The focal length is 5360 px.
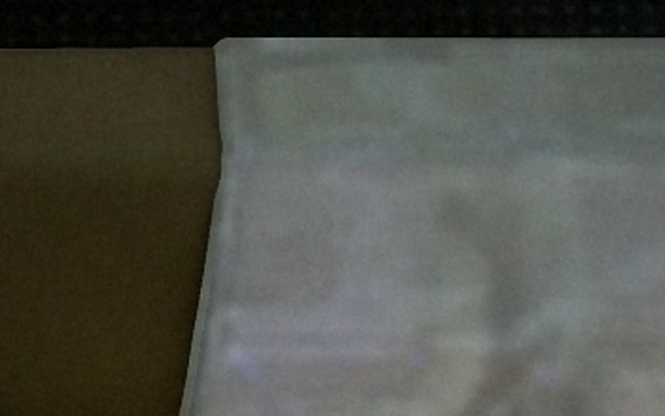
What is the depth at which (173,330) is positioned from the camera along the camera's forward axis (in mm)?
4620

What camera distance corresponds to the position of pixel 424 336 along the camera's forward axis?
4609 mm

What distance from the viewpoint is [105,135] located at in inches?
178.09

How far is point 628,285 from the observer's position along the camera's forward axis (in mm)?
4600

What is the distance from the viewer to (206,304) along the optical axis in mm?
4580

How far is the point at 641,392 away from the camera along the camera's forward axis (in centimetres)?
466.4

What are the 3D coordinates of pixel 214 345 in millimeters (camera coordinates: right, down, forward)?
(-101, 118, 4601)

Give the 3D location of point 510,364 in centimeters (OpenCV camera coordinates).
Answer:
(15.4, 13.5, 463.3)

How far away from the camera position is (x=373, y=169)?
4535mm

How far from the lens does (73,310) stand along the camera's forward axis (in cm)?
459.7

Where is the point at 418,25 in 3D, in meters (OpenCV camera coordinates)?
(0.090, -0.190, 5.599)

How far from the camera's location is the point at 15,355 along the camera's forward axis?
4623 mm
